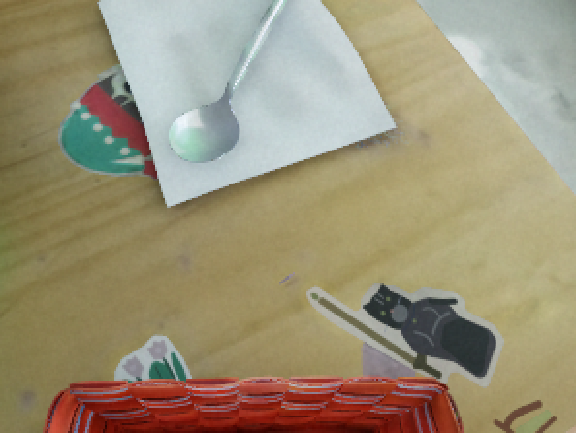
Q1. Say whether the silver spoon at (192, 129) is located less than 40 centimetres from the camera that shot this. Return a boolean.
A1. true

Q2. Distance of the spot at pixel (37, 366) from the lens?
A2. 25.4 centimetres

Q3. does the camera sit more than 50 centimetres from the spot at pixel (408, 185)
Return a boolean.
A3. false

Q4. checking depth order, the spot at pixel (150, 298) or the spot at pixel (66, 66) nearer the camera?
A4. the spot at pixel (150, 298)

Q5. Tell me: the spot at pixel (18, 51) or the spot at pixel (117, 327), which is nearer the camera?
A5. the spot at pixel (117, 327)

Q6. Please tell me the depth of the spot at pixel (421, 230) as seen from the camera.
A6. 29.9 centimetres

